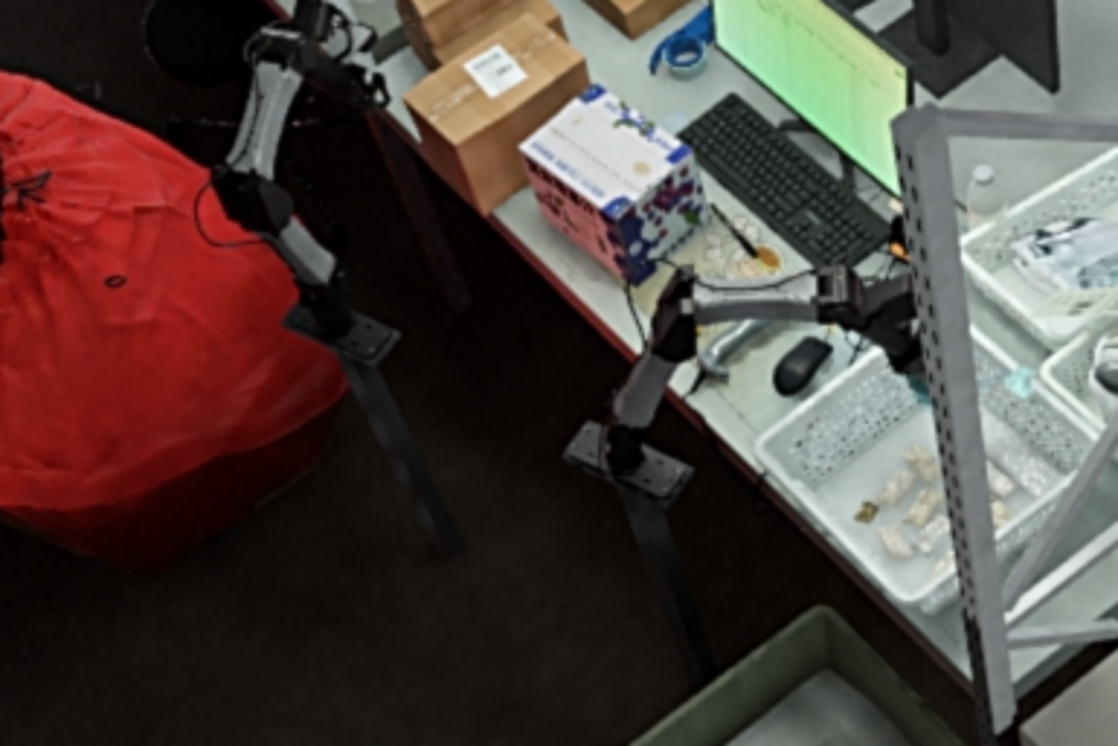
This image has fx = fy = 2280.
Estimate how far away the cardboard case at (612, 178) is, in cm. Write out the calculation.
Real span ≈ 31.1 cm
Endpoints: (553, 119), (683, 249)
Span in the image = sqrt((683 - 553)^2 + (249 - 119)^2) = 184 px
Depth = focal length * real span / span in the image = 2280 * 31.1 / 184 = 385.4 cm
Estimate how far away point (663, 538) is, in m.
3.900
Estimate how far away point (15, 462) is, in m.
4.160
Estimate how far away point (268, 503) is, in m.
4.729
